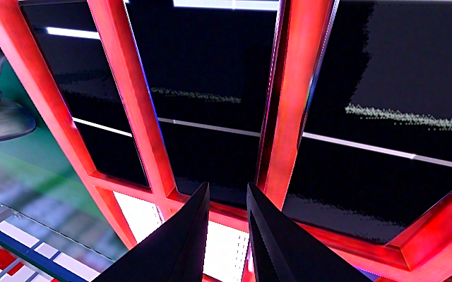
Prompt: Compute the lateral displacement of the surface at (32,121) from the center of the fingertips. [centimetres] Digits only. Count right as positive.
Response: -27.9

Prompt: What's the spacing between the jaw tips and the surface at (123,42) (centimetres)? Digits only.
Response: 10.9

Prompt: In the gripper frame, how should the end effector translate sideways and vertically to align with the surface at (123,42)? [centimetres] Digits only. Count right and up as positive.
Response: (-6.3, 7.7)

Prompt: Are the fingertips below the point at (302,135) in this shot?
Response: yes

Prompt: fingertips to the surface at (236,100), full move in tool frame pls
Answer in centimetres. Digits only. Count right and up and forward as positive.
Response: (0.5, 4.7, 2.1)

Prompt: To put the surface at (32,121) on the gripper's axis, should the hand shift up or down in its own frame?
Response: down

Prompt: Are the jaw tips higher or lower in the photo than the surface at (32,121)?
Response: lower

